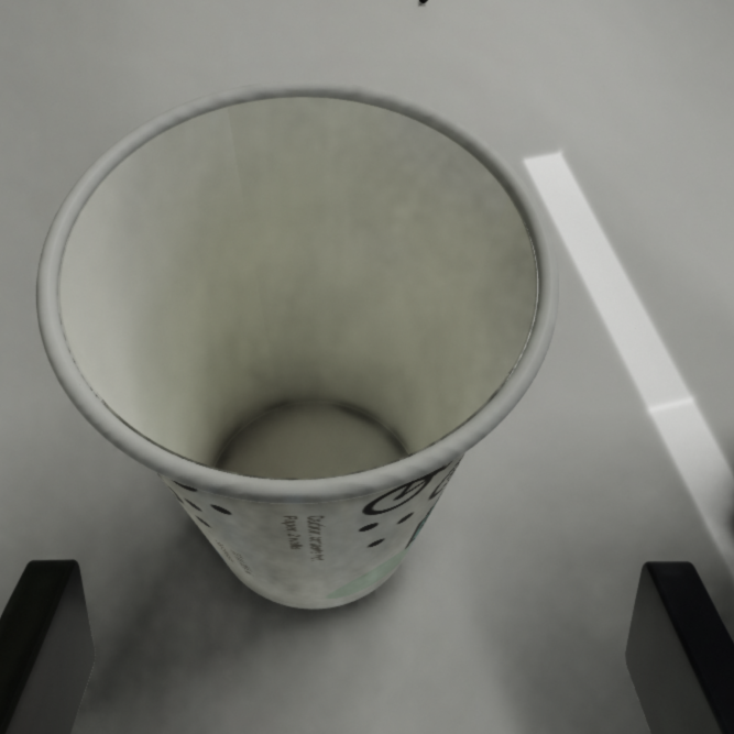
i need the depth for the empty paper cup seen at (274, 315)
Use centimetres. About 22.1 cm from the camera.
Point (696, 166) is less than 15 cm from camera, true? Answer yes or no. No
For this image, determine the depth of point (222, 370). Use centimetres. 22.5 cm.
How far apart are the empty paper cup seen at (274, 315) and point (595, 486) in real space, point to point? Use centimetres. That's roughly 10.7 cm.
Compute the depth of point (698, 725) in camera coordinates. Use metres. Looks like 0.110 m.
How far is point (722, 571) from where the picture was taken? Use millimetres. Roughly 241 mm from the viewpoint.
